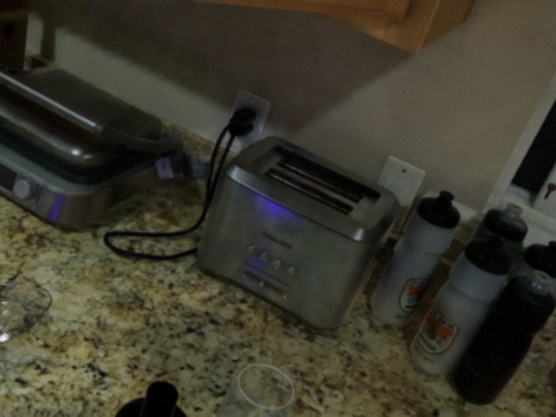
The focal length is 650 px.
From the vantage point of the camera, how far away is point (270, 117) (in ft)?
3.825

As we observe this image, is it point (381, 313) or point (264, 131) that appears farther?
point (264, 131)

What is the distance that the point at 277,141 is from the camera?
42.55 inches

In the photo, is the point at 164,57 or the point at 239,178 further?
the point at 164,57

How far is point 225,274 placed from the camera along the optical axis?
1022 mm

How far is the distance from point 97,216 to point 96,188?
80 mm

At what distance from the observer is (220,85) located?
118.7cm

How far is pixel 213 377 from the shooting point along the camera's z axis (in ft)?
2.847

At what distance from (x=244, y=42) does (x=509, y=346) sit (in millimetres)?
651

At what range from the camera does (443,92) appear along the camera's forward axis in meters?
1.021

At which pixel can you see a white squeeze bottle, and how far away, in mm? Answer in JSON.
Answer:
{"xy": [469, 302], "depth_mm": 932}

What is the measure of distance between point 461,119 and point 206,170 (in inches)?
16.58

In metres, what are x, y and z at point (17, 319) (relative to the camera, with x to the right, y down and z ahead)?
(-0.342, 0.147, 0.853)

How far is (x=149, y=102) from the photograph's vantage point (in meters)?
1.269

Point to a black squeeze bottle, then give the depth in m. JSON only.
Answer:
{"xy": [533, 304], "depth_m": 0.874}

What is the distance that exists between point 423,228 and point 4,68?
0.775m

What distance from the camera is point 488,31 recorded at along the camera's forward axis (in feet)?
3.156

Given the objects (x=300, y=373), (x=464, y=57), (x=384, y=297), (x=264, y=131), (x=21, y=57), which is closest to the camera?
(x=300, y=373)

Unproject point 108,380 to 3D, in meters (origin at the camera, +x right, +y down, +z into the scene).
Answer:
(-0.212, 0.216, 0.812)

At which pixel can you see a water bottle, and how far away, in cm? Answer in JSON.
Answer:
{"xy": [418, 260], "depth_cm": 101.1}
